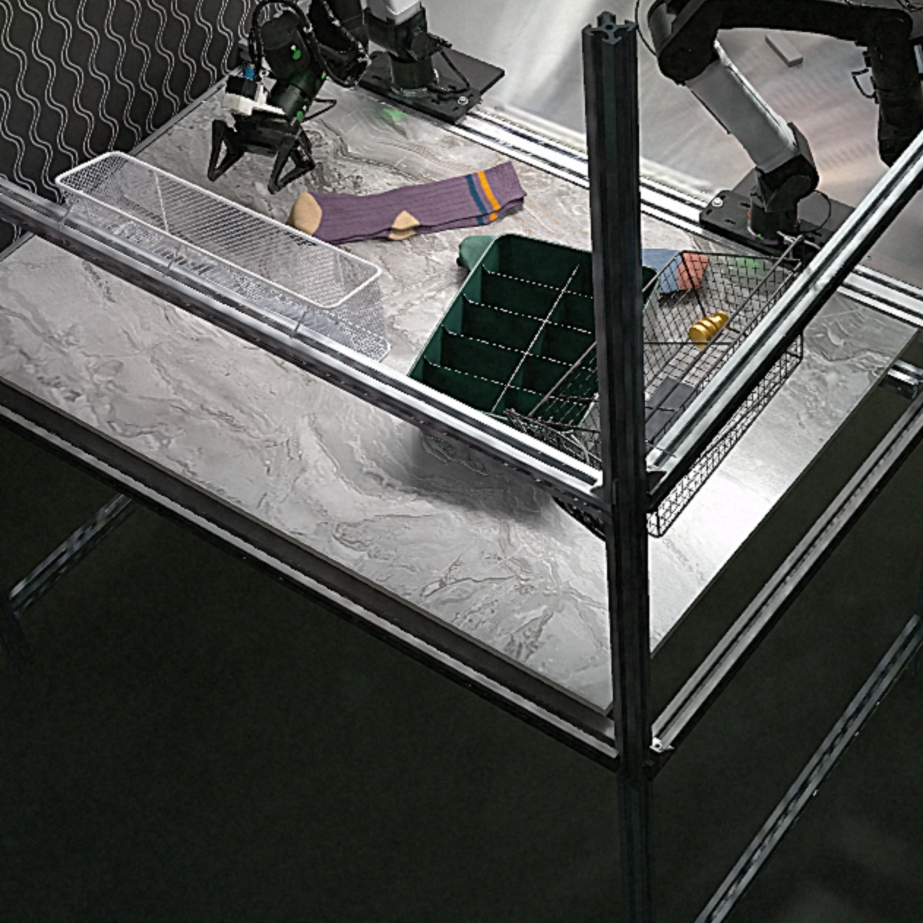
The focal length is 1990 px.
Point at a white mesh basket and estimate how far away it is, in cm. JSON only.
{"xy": [359, 328], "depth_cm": 205.0}
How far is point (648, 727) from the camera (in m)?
2.121
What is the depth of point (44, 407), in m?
2.546
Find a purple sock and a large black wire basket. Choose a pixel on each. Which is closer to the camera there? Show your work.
Purple sock: at (420, 205), depth ≈ 273.6 cm
Large black wire basket: at (787, 240), depth ≈ 204.3 cm
Depths: 204.3 < 273.6
Closer: large black wire basket
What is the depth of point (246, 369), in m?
2.545
